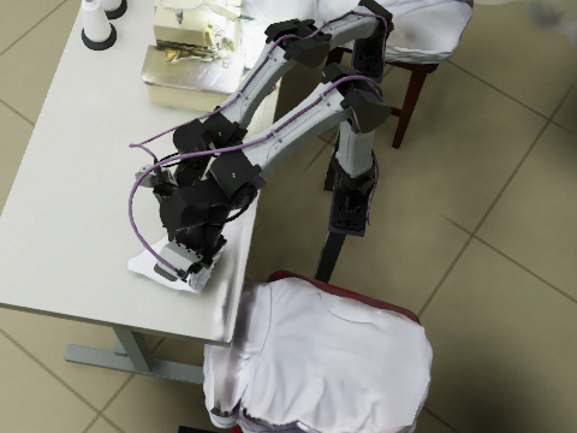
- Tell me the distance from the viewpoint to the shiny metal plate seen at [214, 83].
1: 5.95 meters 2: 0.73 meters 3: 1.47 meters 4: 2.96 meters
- 3
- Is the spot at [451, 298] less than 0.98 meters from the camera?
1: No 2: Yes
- 1
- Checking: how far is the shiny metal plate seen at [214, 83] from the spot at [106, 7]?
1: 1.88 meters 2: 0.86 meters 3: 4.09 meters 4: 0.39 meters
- 4
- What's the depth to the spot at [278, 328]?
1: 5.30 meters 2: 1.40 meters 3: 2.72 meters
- 2
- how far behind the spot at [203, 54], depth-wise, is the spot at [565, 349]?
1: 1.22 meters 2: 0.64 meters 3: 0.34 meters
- 2
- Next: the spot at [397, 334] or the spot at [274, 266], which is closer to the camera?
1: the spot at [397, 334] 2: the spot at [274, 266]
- 1
